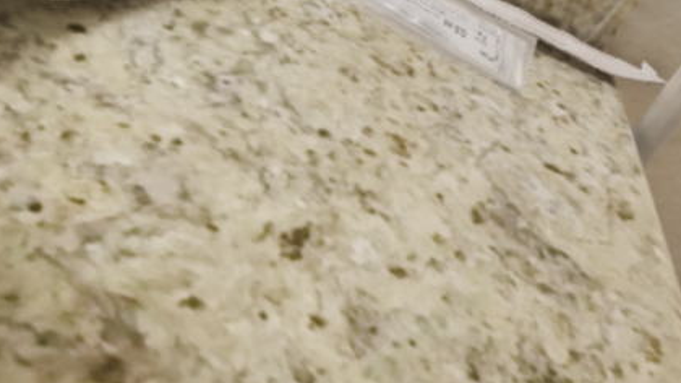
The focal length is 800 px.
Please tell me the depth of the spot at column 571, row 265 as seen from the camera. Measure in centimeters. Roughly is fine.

31cm.

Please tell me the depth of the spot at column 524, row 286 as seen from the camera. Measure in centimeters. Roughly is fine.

29cm.

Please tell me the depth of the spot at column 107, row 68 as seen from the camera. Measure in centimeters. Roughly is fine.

27cm.

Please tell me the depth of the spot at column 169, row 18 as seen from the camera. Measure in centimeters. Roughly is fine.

31cm.

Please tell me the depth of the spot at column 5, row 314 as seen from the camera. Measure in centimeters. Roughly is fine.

19cm.

